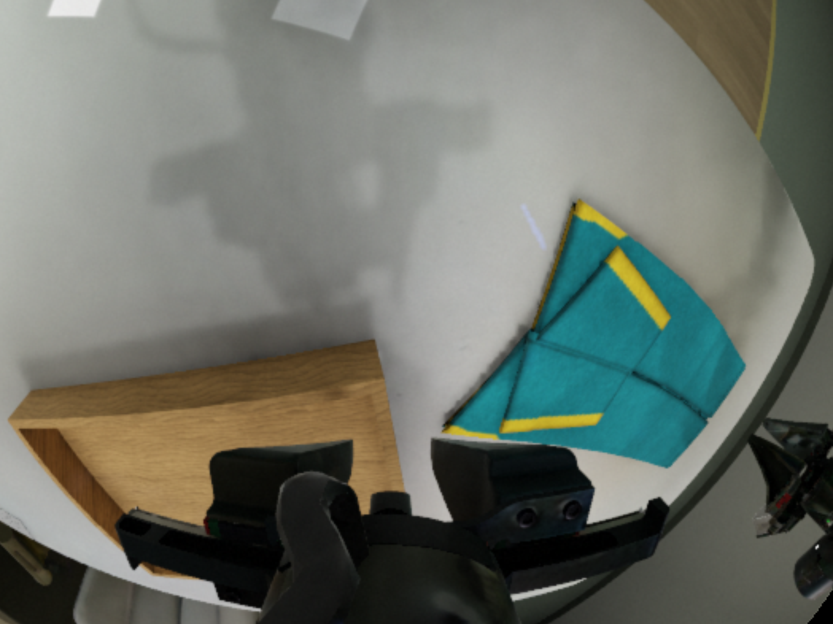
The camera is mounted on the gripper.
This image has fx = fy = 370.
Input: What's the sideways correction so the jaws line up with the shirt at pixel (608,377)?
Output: 169 mm right
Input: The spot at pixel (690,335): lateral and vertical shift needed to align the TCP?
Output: 277 mm right, 31 mm up
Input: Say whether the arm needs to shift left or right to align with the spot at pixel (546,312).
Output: right
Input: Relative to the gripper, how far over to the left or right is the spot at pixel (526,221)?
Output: 78 mm right
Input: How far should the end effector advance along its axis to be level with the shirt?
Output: 77 mm
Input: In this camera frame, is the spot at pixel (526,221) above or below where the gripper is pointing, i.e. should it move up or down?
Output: up
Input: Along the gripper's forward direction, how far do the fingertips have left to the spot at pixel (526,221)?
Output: 32 mm
